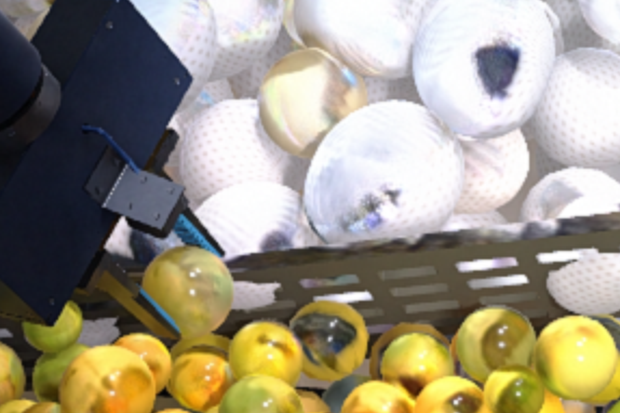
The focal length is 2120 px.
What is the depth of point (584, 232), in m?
1.280
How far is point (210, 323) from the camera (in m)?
1.182
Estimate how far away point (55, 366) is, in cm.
139.2
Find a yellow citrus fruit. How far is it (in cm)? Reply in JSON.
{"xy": [191, 271], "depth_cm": 117.1}
